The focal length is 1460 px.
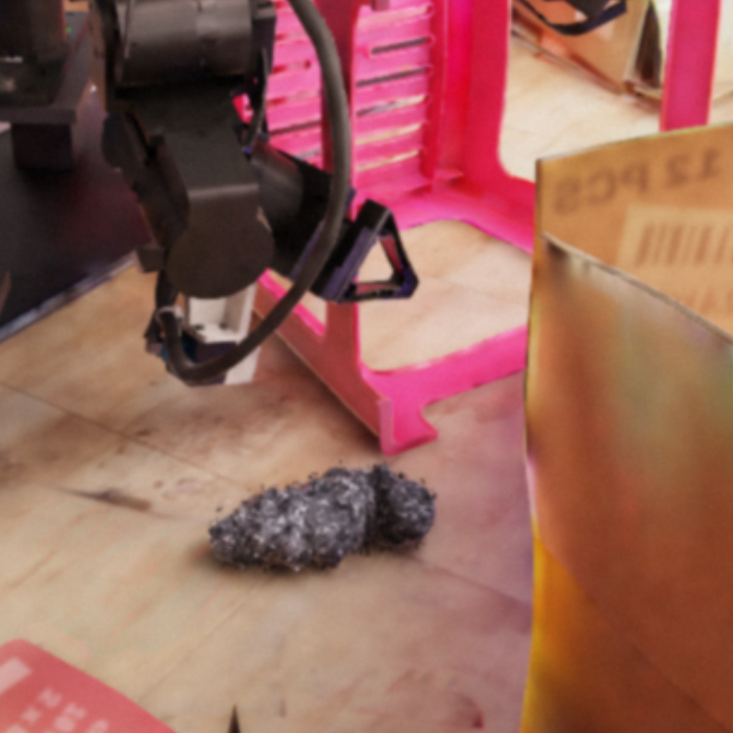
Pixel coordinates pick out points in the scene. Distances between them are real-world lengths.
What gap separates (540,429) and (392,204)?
79.5 cm

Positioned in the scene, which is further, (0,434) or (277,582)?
(0,434)

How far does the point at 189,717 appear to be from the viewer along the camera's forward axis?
2.379 ft

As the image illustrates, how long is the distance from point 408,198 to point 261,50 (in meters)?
0.492

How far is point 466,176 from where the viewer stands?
1.242m

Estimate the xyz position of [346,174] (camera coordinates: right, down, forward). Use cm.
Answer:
(-1.0, -9.2, 69.6)

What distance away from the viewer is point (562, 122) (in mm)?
1393

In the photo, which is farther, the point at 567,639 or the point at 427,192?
the point at 427,192

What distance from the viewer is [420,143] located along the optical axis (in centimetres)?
121.6

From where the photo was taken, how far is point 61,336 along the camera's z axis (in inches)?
40.54

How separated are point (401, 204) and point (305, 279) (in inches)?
20.46

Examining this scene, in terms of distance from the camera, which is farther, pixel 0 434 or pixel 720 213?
pixel 0 434

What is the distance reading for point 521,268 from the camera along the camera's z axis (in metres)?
1.139

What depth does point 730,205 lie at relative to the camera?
46.7cm

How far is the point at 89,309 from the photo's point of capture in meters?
1.064

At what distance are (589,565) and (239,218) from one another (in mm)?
332

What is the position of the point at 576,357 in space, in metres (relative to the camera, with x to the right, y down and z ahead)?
(0.059, -0.003, 0.412)
